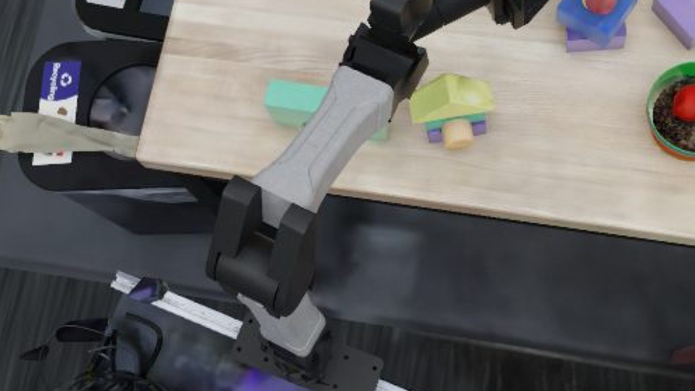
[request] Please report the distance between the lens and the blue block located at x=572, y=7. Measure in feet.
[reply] 4.2 ft
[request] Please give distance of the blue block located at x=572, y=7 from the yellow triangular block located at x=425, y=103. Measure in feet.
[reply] 0.7 ft
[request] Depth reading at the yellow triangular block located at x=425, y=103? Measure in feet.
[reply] 4.1 ft
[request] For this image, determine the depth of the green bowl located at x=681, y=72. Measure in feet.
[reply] 4.1 ft
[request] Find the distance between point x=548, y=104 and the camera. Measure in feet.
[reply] 4.4 ft
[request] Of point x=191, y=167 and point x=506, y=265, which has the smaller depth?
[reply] point x=191, y=167
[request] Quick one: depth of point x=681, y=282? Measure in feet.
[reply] 7.3 ft
